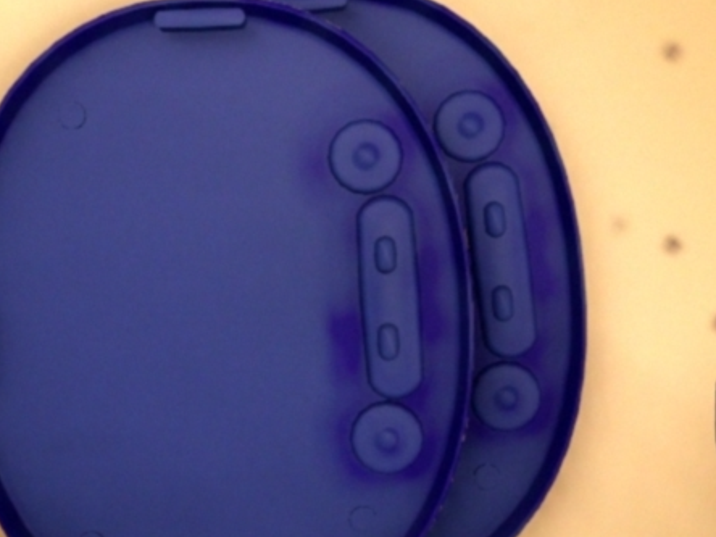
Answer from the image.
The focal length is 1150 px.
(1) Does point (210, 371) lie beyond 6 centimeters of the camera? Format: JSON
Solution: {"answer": true}
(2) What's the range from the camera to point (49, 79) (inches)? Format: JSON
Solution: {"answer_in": 5.7}
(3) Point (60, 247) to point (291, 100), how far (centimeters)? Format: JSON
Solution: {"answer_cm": 3.5}
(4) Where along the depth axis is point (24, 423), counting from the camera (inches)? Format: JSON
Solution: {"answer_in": 5.8}
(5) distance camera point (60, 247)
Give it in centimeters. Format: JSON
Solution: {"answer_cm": 14.5}
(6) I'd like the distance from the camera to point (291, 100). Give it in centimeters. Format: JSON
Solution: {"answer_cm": 14.5}
